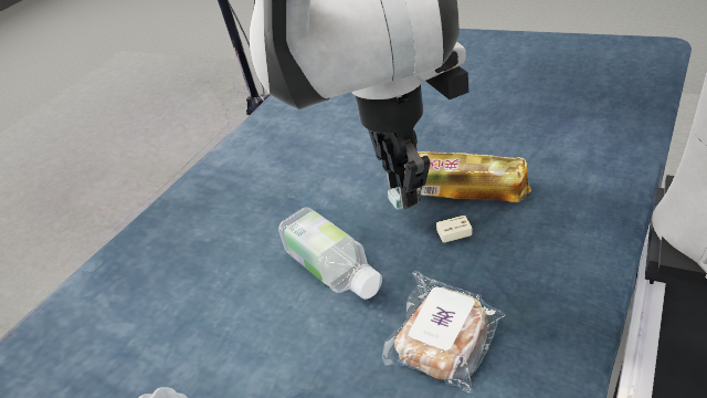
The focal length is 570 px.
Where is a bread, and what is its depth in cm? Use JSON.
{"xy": [441, 342], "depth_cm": 57.6}
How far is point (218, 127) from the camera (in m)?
2.556
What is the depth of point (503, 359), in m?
0.597
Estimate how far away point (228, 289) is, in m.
0.733
